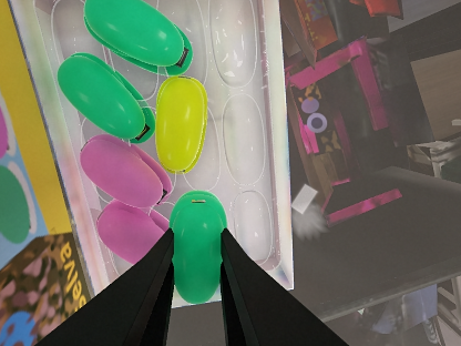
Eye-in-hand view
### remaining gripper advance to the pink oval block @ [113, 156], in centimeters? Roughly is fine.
2 cm.

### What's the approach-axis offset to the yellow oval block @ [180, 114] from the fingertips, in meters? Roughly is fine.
0.02 m.

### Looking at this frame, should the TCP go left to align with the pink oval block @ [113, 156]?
Yes.

